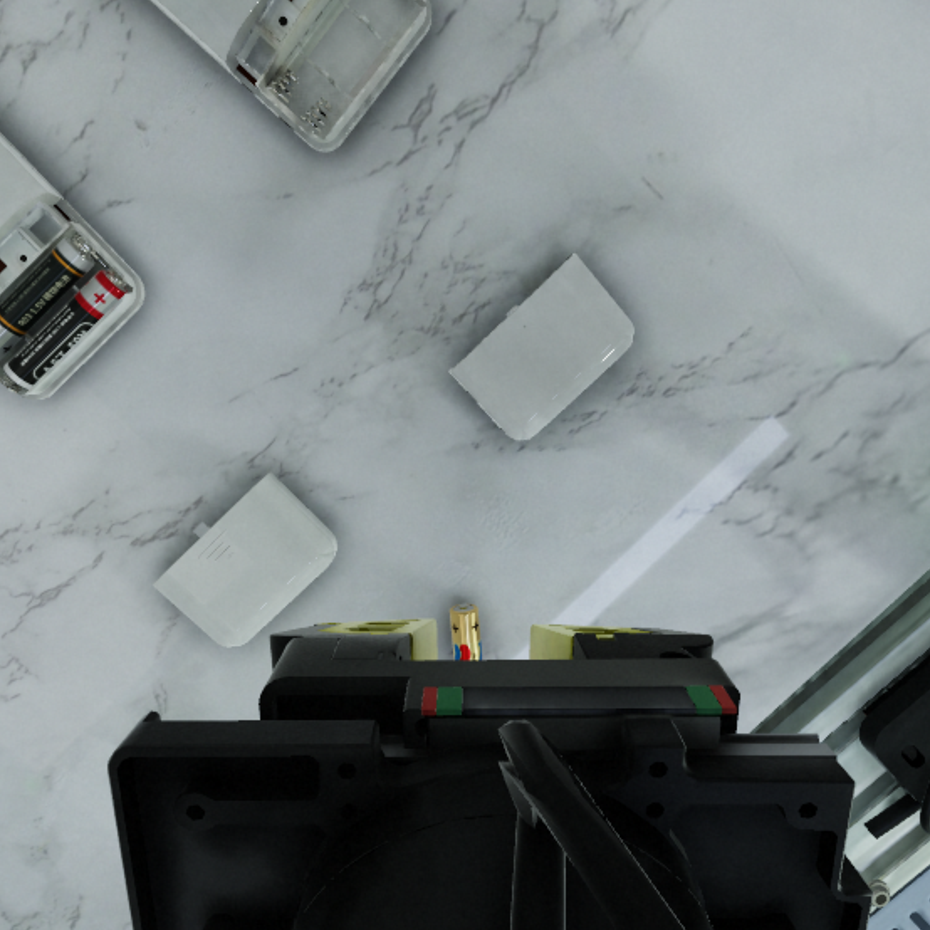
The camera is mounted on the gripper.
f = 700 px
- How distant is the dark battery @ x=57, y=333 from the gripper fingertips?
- 15.6 centimeters.
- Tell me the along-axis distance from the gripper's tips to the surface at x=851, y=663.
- 7.4 centimeters.
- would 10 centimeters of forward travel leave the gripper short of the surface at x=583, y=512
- No.
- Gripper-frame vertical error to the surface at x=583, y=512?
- Up 2.2 centimeters.
